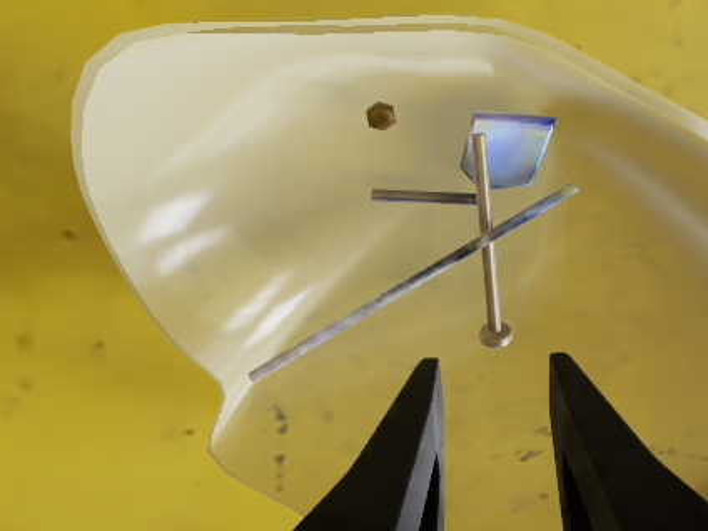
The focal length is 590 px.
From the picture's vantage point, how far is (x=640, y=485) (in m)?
0.062

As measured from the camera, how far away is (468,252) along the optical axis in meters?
0.114

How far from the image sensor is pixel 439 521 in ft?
0.317

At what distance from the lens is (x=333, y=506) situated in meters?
0.068

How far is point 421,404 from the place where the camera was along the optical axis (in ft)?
0.286

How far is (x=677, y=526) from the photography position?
0.056m

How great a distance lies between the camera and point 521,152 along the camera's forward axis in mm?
109

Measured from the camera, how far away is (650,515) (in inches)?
2.28
